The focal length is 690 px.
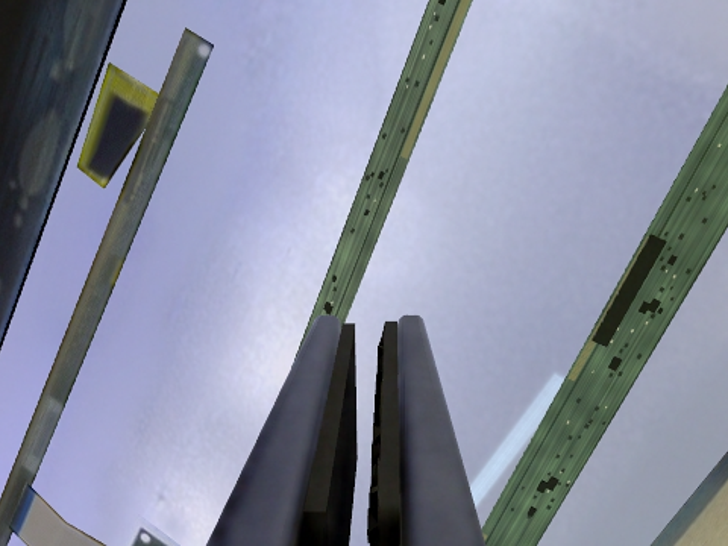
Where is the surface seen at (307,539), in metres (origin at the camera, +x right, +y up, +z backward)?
(-0.005, -0.024, -0.062)

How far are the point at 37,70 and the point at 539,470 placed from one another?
0.226m

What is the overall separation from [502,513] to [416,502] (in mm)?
198

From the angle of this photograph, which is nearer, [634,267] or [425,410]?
[425,410]

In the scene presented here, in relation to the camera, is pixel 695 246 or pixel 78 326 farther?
pixel 78 326

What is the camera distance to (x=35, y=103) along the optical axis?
253 mm

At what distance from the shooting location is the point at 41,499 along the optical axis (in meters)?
0.307

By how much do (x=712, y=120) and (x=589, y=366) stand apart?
0.272 ft

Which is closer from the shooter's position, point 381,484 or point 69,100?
point 381,484

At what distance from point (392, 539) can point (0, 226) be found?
0.850 feet

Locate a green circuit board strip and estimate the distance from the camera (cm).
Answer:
[698, 216], 19.7 cm

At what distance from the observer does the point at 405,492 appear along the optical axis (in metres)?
0.063

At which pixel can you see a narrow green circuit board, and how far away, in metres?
[428,61], 0.208 metres

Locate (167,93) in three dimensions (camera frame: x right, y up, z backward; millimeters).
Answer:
(-67, 61, -237)

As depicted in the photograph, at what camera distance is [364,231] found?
22.9 cm

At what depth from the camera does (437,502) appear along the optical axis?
0.061 m

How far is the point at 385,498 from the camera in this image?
0.063 metres

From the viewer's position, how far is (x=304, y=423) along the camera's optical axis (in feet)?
0.247

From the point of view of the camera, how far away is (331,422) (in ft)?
0.255
